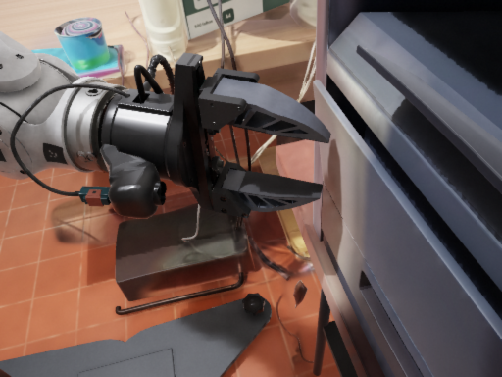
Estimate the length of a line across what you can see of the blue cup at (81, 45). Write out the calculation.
Actual size: about 9.9 cm
Endpoints: (75, 18), (88, 69)
Apparent size = sqrt((88 - 75)^2 + (69 - 18)^2) = 53 px
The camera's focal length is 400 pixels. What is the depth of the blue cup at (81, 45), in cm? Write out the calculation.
Distance = focal length * actual size / apparent size = 400 * 9.9 / 53 = 74.7 cm
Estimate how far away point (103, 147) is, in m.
0.301
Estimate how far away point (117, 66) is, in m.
0.747
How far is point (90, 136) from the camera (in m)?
0.305
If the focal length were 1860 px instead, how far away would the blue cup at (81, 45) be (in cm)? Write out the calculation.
Distance = focal length * actual size / apparent size = 1860 * 9.9 / 53 = 347.4 cm
